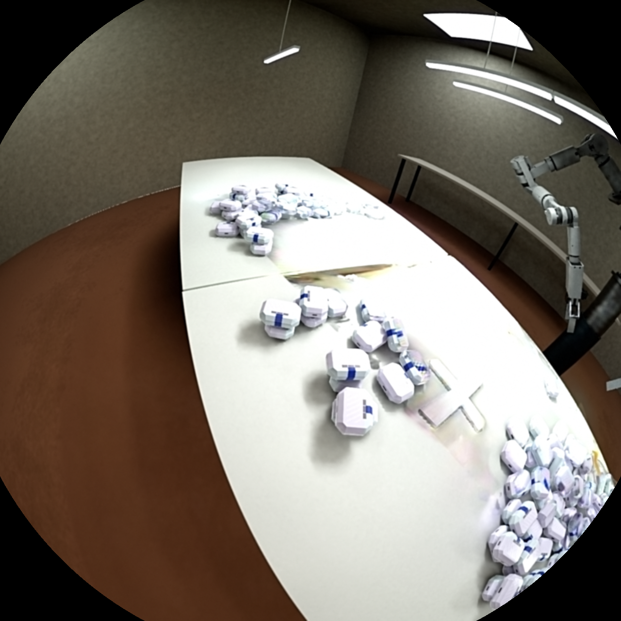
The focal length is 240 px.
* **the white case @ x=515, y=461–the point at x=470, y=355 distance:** 22 cm.
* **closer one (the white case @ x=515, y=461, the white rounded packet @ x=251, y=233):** The white case.
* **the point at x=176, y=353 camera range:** 109 cm.
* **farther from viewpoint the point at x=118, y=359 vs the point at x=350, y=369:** The point at x=118, y=359.
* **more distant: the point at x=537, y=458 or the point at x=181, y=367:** The point at x=181, y=367.
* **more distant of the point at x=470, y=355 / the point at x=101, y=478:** The point at x=101, y=478.
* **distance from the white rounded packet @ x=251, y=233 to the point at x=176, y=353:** 91 cm.
